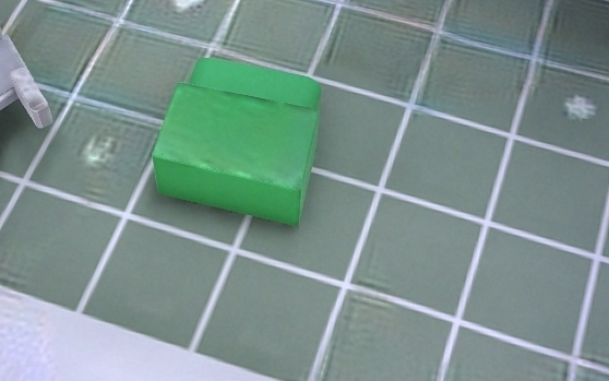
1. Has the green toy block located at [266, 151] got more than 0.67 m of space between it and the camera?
no
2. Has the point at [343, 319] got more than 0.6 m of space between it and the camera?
no
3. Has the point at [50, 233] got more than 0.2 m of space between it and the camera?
yes
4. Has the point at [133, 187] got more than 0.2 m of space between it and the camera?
yes
